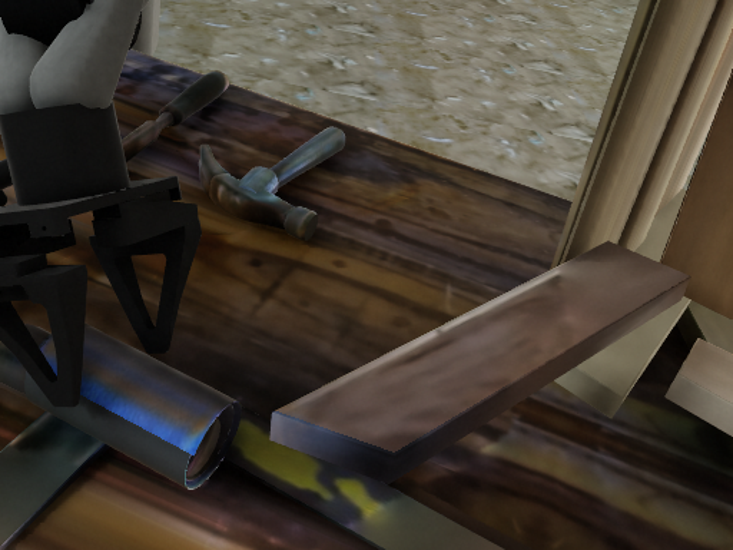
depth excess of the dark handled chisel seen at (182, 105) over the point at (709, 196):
0.252 meters
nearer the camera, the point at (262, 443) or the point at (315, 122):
the point at (262, 443)
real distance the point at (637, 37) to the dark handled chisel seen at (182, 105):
0.464 meters
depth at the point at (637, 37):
0.431 meters
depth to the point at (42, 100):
0.393 meters
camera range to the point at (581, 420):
0.559 meters
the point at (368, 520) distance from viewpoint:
0.448 meters
